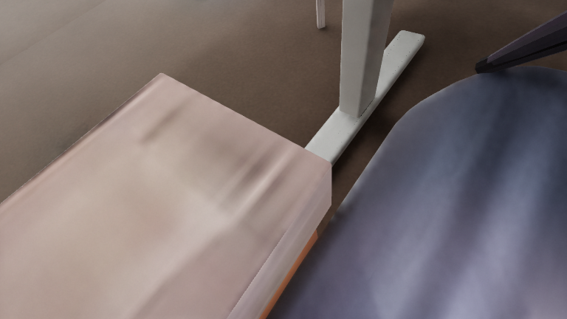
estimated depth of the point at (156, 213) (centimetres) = 11
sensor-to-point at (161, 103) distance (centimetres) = 15
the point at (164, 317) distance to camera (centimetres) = 9
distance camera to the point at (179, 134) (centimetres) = 13
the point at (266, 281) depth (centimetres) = 10
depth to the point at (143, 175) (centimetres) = 12
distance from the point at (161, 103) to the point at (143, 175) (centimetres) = 5
